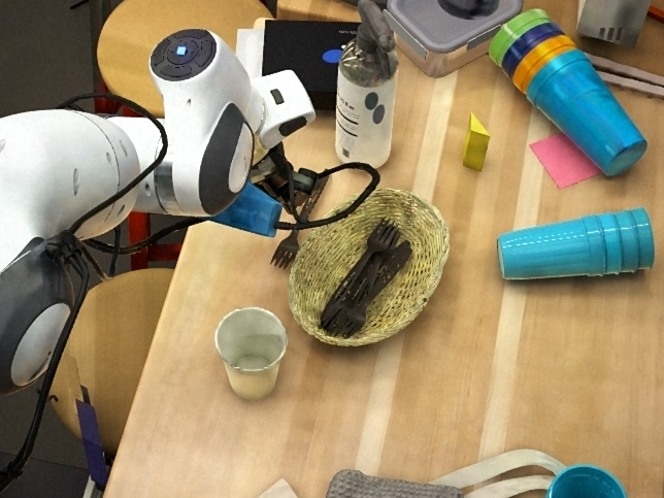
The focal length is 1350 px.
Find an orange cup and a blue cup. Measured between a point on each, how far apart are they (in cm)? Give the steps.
Orange cup: pixel (545, 47), depth ≈ 171.9 cm
Blue cup: pixel (586, 105), depth ≈ 168.1 cm
Difference in the image plane ≈ 8.7 cm
Depth difference = 171.9 - 168.1 = 3.8 cm
Straight-line distance = sqrt(difference in the image plane^2 + depth difference^2) = sqrt(8.7^2 + 3.8^2) = 9.5 cm
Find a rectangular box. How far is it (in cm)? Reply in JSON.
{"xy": [610, 18], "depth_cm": 175.2}
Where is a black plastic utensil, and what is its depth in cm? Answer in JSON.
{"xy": [289, 242], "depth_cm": 165.2}
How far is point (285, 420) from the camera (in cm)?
151.6
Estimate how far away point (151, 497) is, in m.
1.463
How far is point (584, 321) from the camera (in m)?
1.589
